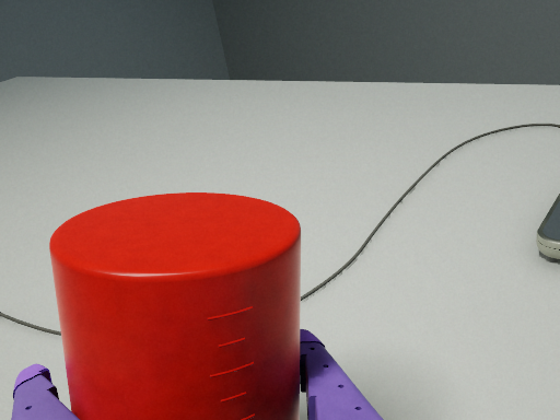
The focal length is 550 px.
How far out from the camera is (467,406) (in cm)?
24.0

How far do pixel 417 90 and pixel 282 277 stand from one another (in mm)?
561

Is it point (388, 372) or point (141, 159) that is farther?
point (141, 159)

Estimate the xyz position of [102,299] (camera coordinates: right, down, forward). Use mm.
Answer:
(-40, 20, 122)

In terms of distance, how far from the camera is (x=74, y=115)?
843mm

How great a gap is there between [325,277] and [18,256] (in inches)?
10.41

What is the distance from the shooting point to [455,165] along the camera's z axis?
0.452 meters

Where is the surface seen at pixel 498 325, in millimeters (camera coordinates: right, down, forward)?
(112, 59, 280)

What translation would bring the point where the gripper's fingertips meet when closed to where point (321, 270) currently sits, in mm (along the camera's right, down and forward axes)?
(36, -4, 169)

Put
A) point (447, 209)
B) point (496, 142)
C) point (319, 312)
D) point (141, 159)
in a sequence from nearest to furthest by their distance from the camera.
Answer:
point (319, 312) → point (447, 209) → point (496, 142) → point (141, 159)

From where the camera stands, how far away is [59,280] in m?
0.131

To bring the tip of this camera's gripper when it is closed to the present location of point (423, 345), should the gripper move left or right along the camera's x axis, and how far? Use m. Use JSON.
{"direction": "right", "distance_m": 0.082}

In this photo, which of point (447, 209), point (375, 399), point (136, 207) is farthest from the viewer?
point (447, 209)

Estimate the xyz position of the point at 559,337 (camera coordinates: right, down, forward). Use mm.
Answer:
(136, 62, 266)

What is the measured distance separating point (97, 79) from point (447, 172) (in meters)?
0.830

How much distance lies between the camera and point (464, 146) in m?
0.484

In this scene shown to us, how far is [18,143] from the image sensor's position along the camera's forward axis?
756 millimetres

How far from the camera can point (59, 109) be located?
0.895 m

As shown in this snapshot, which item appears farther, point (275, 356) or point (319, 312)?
point (319, 312)

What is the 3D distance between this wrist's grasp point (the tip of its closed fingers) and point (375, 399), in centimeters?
9.8

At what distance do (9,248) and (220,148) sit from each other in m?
0.232

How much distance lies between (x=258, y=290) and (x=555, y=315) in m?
0.212

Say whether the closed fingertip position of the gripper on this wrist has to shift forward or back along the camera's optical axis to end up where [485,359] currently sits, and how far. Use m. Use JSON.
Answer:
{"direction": "forward", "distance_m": 0.078}

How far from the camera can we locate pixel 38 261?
0.433 m

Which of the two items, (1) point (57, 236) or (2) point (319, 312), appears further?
(2) point (319, 312)

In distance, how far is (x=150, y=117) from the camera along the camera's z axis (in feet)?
2.473
